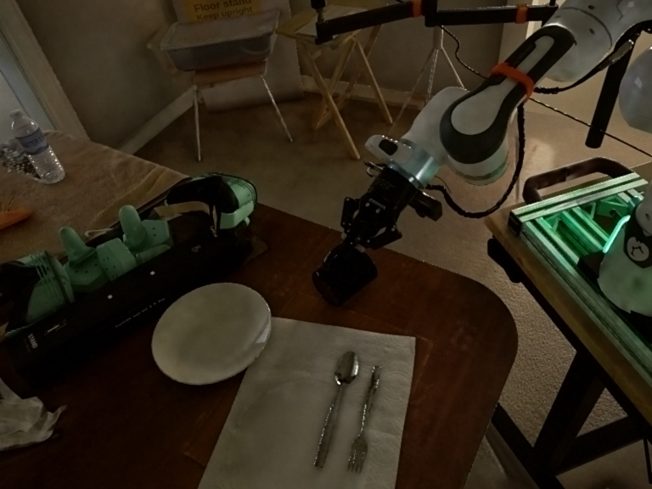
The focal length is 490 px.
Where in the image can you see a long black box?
[98, 314]

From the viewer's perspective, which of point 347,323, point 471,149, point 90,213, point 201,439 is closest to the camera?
point 471,149

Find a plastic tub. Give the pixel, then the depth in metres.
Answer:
(259, 41), 2.484 metres

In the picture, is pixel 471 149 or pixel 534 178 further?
pixel 534 178

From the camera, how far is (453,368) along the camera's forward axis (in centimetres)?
82.7

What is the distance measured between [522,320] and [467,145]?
4.098 ft

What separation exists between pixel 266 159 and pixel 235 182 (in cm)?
160.2

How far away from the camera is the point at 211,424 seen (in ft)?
2.63

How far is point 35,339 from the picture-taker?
0.88m

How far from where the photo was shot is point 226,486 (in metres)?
0.73

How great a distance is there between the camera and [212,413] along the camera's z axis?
81.6 cm

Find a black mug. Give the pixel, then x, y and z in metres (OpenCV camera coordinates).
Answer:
(345,281), at (0.034, 0.066, 0.875)

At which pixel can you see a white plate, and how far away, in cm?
(199,328), 93.2 cm

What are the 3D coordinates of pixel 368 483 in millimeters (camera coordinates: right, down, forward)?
(61, 345, 711)

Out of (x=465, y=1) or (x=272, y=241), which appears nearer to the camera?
(x=272, y=241)

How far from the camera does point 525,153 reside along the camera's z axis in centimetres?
245.2

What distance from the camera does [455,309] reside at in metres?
0.91

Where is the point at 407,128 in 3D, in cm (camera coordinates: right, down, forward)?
(45.1, -63.8, 271.3)

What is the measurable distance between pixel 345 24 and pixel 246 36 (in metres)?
1.70

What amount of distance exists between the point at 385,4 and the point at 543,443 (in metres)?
1.93

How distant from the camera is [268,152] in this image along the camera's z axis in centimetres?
270.1

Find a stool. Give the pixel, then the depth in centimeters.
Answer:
(244, 73), 253.6 centimeters
